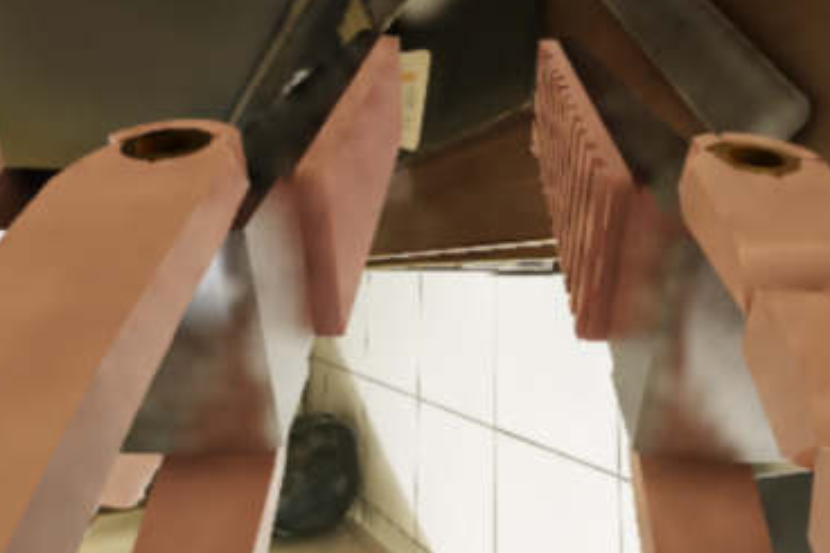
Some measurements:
What is the lateral distance, with direction, from the gripper tips to the dark grey remote at (722,104)?
a. left 0.105 metres b. right 0.105 metres
b.
need to line the fingers up with the spot at pixel (767,16), which way, left or right?
a. left b. right
b.
To center the gripper's aim on the dark grey remote at (722,104), which vertical direction in the camera picture?
a. up b. down
b.
How much more forward travel do the fingers need to be level with the dark grey remote at (722,104)?
a. 0.266 metres b. 0.133 metres
b.
